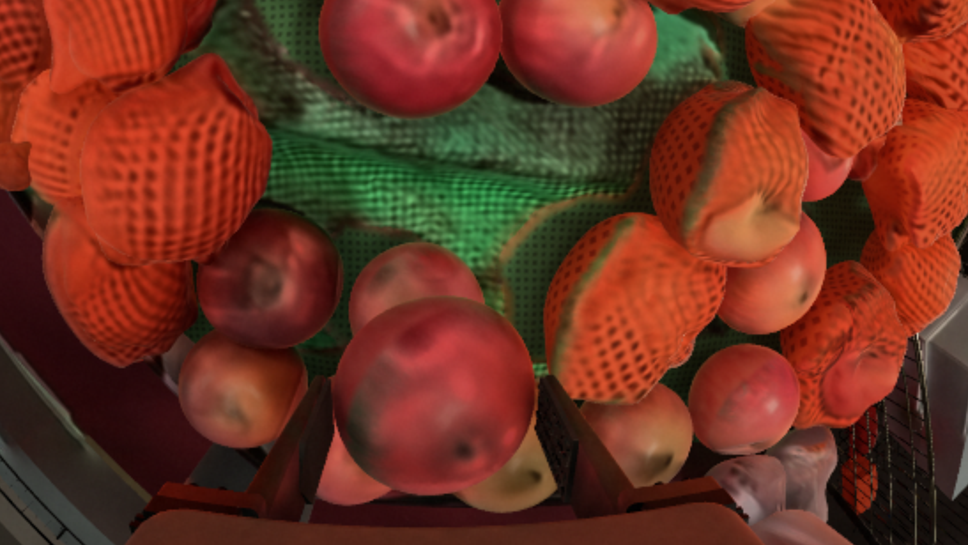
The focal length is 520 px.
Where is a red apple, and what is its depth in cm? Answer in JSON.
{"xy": [460, 370], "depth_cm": 17.2}
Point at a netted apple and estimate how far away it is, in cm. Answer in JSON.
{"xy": [195, 154], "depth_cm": 21.2}
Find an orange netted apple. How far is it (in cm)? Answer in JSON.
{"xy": [737, 199], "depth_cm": 20.3}
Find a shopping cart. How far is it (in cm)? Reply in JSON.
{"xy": [868, 537], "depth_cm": 71.0}
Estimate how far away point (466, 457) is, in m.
0.172
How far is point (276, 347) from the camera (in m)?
0.288
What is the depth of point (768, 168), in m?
0.200
